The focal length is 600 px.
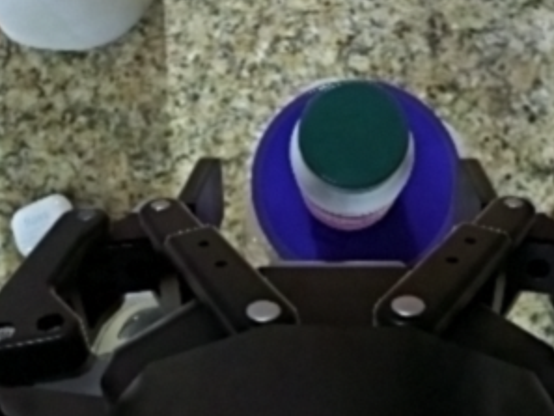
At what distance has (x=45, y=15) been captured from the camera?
44.5 centimetres

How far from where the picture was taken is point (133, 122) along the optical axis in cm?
51.5

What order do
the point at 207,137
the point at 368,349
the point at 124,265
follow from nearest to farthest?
the point at 368,349 → the point at 124,265 → the point at 207,137

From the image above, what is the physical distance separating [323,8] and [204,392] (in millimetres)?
491

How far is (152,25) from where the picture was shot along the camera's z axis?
0.53 m

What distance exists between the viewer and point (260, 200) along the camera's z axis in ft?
1.04

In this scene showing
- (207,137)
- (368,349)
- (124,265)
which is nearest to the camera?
(368,349)

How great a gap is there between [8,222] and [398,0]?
40.5cm

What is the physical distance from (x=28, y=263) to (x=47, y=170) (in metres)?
0.42

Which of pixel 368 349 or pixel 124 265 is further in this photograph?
pixel 124 265

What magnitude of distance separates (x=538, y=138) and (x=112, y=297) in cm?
42.5

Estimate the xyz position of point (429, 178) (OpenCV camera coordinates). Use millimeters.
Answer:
(80, -15, 311)

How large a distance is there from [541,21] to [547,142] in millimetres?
115

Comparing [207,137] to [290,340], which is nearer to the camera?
[290,340]

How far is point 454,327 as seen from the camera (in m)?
0.11

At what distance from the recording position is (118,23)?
0.50 metres

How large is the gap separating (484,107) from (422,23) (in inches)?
3.65

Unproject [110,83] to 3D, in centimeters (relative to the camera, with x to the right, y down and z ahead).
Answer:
(-15.1, -10.9, 52.2)

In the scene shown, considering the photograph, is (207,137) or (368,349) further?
(207,137)

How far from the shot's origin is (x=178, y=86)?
1.690ft

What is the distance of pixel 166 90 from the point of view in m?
0.52

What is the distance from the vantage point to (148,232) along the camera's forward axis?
0.15 meters

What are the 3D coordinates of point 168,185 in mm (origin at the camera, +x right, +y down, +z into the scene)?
(-91, -18, 504)
